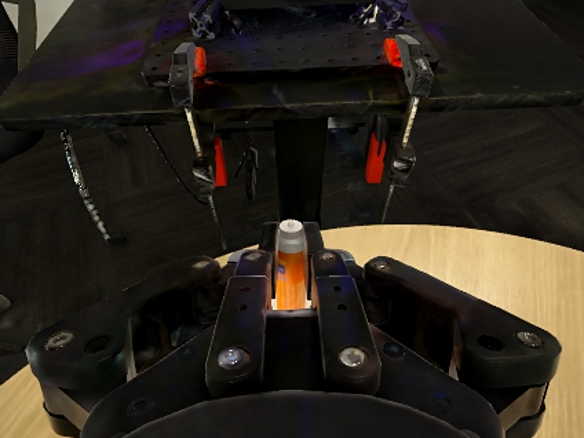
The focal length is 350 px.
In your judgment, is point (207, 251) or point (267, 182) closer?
point (207, 251)

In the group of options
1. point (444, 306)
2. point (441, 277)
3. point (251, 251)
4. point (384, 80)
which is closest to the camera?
point (444, 306)

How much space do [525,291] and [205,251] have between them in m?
0.995

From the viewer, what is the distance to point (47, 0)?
4.051ft

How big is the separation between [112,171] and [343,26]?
126.9 cm

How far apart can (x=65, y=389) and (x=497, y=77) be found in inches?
16.43

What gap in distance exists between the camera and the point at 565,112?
1.595 metres

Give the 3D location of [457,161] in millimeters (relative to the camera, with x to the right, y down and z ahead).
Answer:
(667, -230, 1417)

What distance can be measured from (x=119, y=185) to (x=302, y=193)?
1062mm

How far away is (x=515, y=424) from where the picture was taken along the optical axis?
0.088 m

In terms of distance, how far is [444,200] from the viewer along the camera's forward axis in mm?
1303

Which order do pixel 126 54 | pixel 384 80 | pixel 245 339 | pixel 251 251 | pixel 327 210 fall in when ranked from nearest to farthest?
pixel 245 339, pixel 251 251, pixel 384 80, pixel 126 54, pixel 327 210

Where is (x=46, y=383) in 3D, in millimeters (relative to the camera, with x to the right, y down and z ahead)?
(-58, 39, 84)

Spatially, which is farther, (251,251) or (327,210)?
(327,210)

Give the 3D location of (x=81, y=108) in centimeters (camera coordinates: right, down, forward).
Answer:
(-20.3, -10.7, 33.5)

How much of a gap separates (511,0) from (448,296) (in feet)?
1.727

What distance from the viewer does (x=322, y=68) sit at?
350mm

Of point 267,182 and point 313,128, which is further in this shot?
point 267,182

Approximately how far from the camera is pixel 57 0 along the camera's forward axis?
49.04 inches

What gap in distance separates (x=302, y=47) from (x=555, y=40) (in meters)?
0.288

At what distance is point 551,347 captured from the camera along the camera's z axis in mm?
85

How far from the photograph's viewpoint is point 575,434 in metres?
0.259

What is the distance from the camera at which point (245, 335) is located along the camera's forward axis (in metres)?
0.082
